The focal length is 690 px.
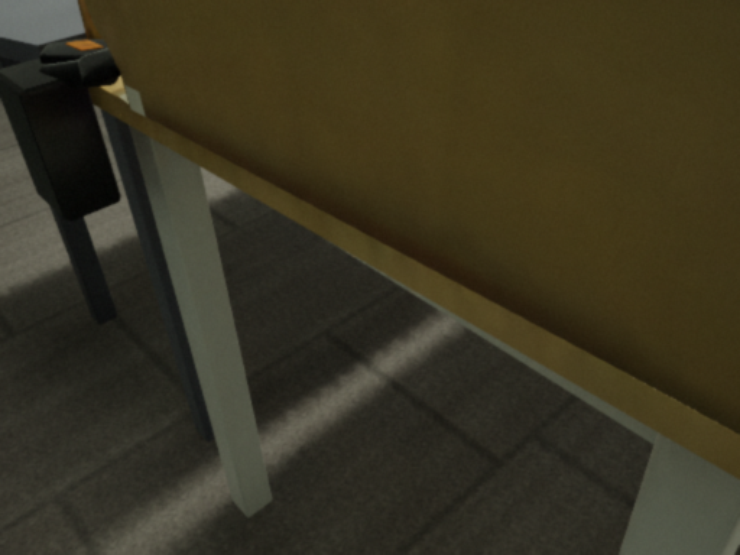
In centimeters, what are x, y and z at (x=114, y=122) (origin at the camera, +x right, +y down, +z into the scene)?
(-32.2, -19.6, 87.2)

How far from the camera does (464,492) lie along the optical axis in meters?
1.145

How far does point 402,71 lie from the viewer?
33.4 cm

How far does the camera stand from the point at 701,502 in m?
0.357

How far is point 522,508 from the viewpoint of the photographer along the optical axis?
1117 millimetres

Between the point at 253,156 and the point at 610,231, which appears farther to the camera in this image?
the point at 253,156

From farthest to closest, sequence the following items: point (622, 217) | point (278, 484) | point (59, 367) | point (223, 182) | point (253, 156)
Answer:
point (223, 182) > point (59, 367) > point (278, 484) > point (253, 156) > point (622, 217)

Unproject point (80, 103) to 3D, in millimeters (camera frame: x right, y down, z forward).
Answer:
(-263, -158, 627)

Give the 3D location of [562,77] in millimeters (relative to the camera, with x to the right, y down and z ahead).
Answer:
(76, -79, 272)

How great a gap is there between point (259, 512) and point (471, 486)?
353 millimetres

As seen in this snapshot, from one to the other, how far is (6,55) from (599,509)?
1.047 meters

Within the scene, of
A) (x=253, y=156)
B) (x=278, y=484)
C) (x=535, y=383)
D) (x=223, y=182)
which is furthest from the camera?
(x=223, y=182)

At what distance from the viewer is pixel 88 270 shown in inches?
56.86

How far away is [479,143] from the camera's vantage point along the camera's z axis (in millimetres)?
320

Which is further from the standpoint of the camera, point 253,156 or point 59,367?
point 59,367

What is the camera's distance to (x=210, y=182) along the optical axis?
2.009 metres

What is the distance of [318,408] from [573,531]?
1.620 ft

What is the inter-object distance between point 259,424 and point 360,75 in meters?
1.016

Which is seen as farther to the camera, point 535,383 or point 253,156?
point 535,383

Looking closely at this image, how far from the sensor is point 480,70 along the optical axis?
0.300 m

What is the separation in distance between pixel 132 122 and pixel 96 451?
0.828 metres

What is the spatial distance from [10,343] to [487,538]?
107.5 cm

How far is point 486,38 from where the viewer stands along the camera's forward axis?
290mm
